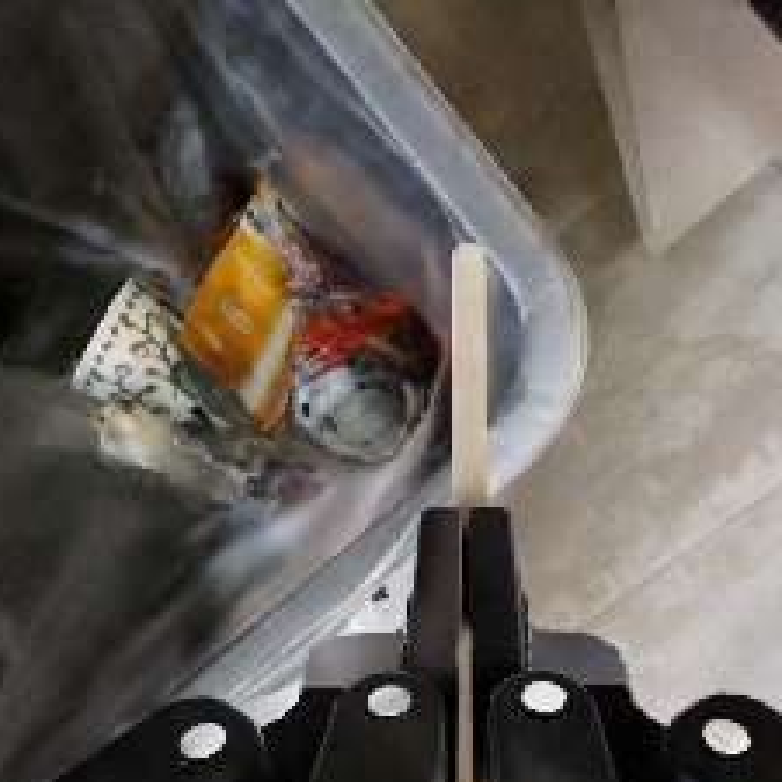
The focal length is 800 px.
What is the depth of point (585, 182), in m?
0.785
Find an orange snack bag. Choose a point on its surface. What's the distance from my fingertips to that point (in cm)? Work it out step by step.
Where the fingertips would meet: at (468, 558), depth ≈ 13.0 cm
Orange snack bag: at (224, 331), depth ≈ 48.2 cm
Forward = object depth - fingertip depth = 48.2 - 13.0 = 35.2 cm
Right of the fingertips ≈ -15.1 cm
Down from the fingertips ≈ -11.1 cm
Total distance = sqrt(forward^2 + right^2 + down^2) = sqrt(35.2^2 + (-15.1)^2 + (-11.1)^2) = 39.9 cm
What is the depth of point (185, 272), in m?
0.499
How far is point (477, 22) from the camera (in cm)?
78.1
